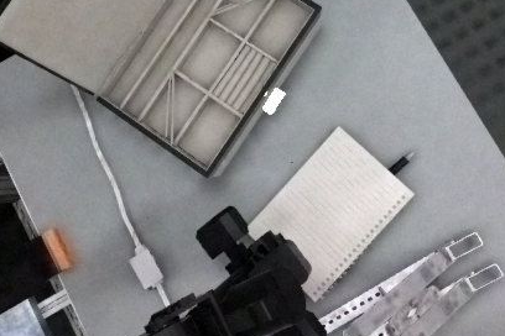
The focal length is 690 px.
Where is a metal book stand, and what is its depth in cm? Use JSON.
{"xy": [428, 313], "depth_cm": 83.2}
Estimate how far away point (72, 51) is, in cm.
82.5
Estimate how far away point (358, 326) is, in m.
0.779
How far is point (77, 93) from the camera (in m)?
0.996
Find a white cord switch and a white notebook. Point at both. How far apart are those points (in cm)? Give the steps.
White cord switch: pixel (146, 276), depth ≈ 92.4 cm
White notebook: pixel (328, 218), depth ≈ 91.2 cm
Gap in the image plane ≈ 25.4 cm
Depth gap = 92.4 - 91.2 = 1.2 cm
Distance = √(gap in the image plane² + depth gap²) = √(25.4² + 1.2²) = 25.4 cm
